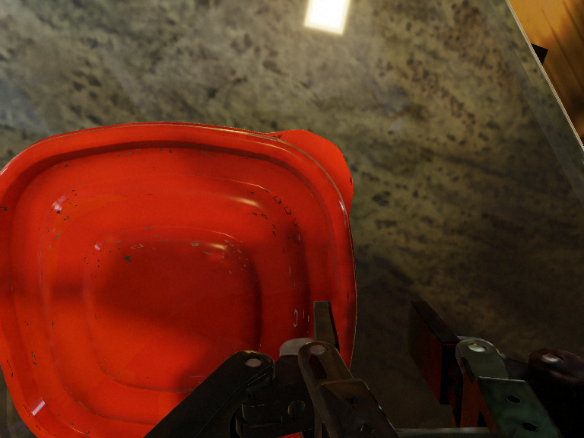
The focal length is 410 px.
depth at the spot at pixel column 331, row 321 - 14.3cm
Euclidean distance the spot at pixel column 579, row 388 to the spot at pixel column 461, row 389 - 3.1cm
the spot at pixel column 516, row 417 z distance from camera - 8.3cm
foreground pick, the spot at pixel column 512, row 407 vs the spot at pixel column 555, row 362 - the spot at pixel column 512, row 407
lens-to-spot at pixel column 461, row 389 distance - 12.4cm
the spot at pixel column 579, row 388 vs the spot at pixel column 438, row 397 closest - the spot at pixel column 579, row 388
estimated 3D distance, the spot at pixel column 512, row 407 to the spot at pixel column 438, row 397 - 4.9cm
